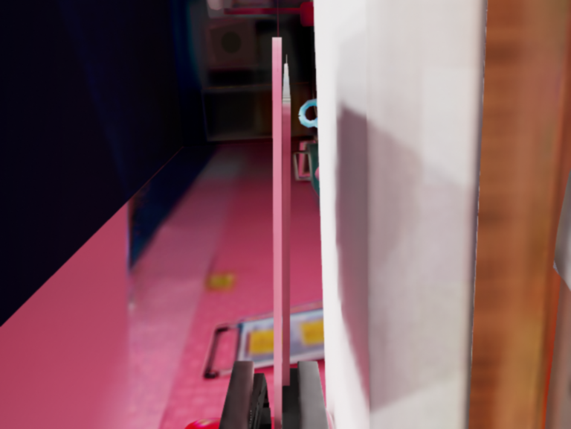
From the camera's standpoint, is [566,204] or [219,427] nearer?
[219,427]

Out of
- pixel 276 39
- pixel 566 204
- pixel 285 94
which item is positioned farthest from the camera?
pixel 566 204

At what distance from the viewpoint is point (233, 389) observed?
10.2 centimetres

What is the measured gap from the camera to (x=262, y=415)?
96mm

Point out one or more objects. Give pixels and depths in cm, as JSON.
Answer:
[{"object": "thin pink packet", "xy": [285, 334], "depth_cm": 10.0}]

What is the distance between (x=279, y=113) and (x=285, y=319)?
0.122 feet

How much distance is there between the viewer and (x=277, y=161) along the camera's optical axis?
86 millimetres

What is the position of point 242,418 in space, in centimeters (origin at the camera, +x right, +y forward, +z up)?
(-0.7, 9.4, -3.5)

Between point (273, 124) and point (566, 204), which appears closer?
point (273, 124)

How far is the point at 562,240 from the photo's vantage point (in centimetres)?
20.9

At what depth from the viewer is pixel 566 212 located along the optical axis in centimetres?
20.5

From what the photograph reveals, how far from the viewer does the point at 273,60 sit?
0.271 ft

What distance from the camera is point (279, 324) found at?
0.304 ft

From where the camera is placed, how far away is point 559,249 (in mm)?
213

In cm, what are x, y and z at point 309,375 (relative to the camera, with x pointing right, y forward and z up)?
(0.5, 10.5, -3.0)
